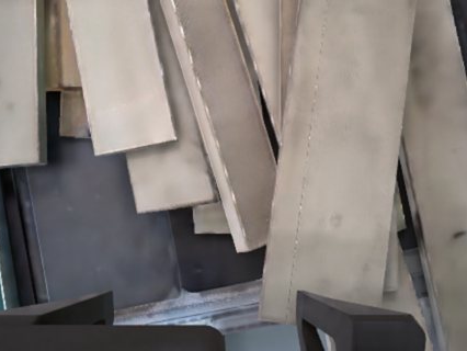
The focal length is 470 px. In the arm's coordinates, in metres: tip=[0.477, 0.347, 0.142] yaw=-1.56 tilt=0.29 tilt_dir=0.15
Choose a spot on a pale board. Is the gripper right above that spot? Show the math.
Pale board: pixel (156, 168)
Going straight down, the gripper lands at: (222, 256)
Offset right in the image ≈ -0.049 m
Offset up in the image ≈ 0.072 m
Image right, in the arm's axes = (cos(yaw), sin(yaw)) = (cos(-1.56), sin(-1.56)) = (0.011, -1.000)
Image up, in the arm's axes = (-sin(yaw), cos(yaw)) = (1.000, 0.011)
Move = offset right × image right + offset up × image up = -0.049 × (0.011, -1.000) + 0.072 × (1.000, 0.011) = (0.071, 0.050) m
New position = tip + move = (0.477, 0.347) + (0.071, 0.050) = (0.548, 0.397) m
Distance to move = √(0.071² + 0.050²) = 0.087 m
Lined up (within 0.02 m)? 0.087 ≥ 0.02, so no
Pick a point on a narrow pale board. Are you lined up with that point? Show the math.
Narrow pale board: pixel (206, 80)
Going straight down, the gripper lands at: (222, 256)
Offset right in the image ≈ -0.011 m
Offset up in the image ≈ 0.137 m
Image right, in the arm's axes = (cos(yaw), sin(yaw)) = (cos(-1.56), sin(-1.56)) = (0.011, -1.000)
Image up, in the arm's axes = (-sin(yaw), cos(yaw)) = (1.000, 0.011)
Move = offset right × image right + offset up × image up = -0.011 × (0.011, -1.000) + 0.137 × (1.000, 0.011) = (0.137, 0.013) m
New position = tip + move = (0.477, 0.347) + (0.137, 0.013) = (0.614, 0.360) m
Distance to move = √(0.137² + 0.013²) = 0.138 m
Lined up (within 0.02 m)? 0.138 ≥ 0.02, so no
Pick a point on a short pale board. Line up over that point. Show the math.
Short pale board: pixel (141, 103)
Going straight down, the gripper lands at: (222, 256)
Offset right in the image ≈ -0.059 m
Offset up in the image ≈ 0.120 m
Image right, in the arm's axes = (cos(yaw), sin(yaw)) = (cos(-1.56), sin(-1.56)) = (0.011, -1.000)
Image up, in the arm's axes = (-sin(yaw), cos(yaw)) = (1.000, 0.011)
Move = offset right × image right + offset up × image up = -0.059 × (0.011, -1.000) + 0.120 × (1.000, 0.011) = (0.119, 0.060) m
New position = tip + move = (0.477, 0.347) + (0.119, 0.060) = (0.596, 0.407) m
Distance to move = √(0.119² + 0.060²) = 0.133 m
Lined up before moving (within 0.02 m)? 0.133 ≥ 0.02, so no
